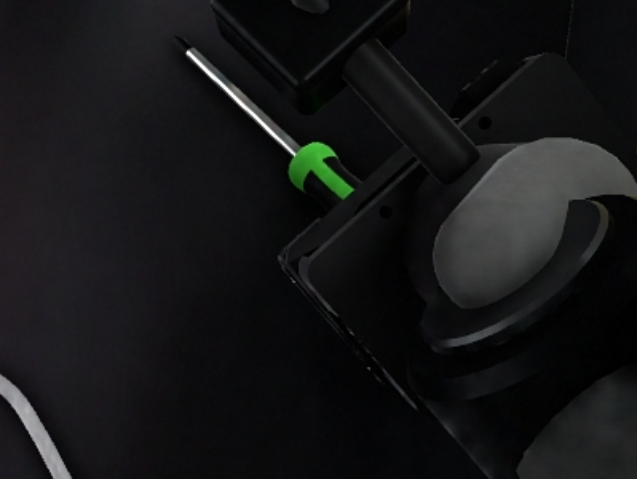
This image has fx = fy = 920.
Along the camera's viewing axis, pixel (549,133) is twenty-nine centimetres out.
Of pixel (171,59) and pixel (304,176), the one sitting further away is pixel (171,59).
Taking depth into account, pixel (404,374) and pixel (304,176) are fourteen centimetres apart.
